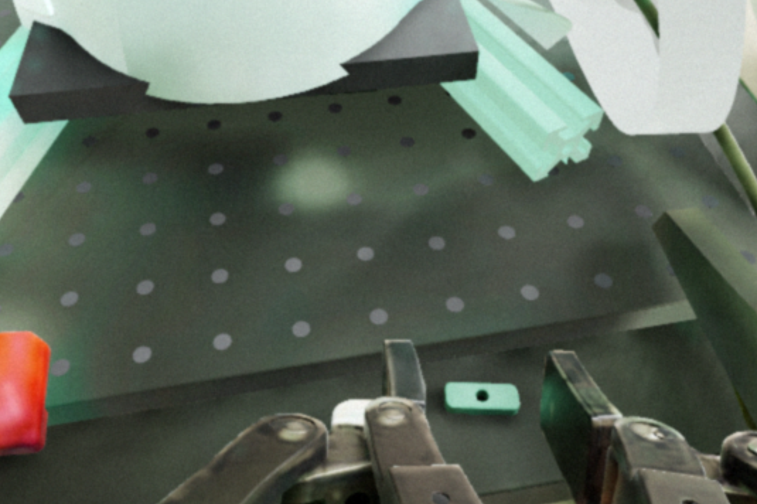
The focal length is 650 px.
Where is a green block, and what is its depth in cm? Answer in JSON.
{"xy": [459, 398], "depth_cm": 20.3}
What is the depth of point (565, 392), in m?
0.14
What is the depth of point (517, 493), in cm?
19.3
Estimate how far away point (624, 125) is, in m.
0.22
